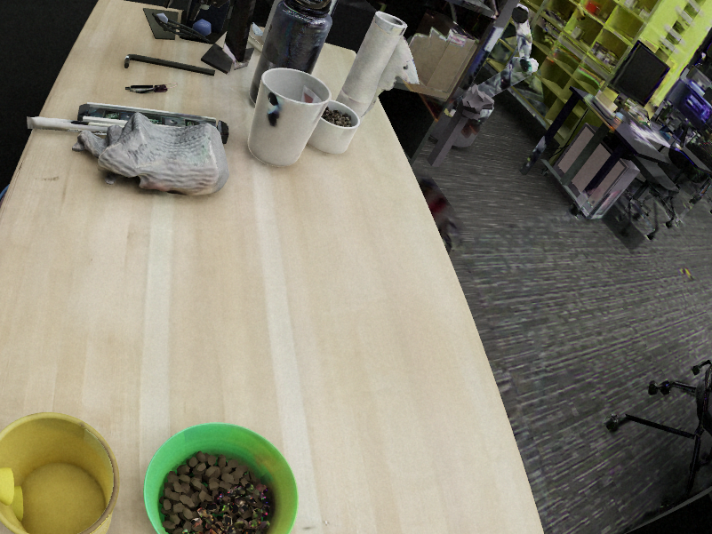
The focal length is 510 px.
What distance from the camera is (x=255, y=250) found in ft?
1.940

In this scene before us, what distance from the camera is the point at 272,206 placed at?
2.146 feet

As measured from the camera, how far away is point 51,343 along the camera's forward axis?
0.406 metres

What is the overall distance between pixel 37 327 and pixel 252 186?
0.344m

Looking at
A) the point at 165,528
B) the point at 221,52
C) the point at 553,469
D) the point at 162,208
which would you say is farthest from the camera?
the point at 553,469

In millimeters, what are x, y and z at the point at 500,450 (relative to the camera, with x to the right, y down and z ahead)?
(170, 209, 545)

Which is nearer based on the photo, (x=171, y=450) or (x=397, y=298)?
(x=171, y=450)

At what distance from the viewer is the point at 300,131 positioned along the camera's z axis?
665mm

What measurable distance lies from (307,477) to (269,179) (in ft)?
1.351

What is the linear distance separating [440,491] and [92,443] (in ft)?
1.112

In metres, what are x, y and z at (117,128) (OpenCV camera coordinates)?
(-0.297, -0.176, 0.574)

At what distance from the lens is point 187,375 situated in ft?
1.478

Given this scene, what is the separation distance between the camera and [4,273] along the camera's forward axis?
42.5 cm

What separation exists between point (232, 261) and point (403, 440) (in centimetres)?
27.2

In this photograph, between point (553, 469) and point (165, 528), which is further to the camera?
point (553, 469)

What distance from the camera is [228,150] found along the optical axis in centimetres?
69.5

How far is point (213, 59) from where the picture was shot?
84.7cm
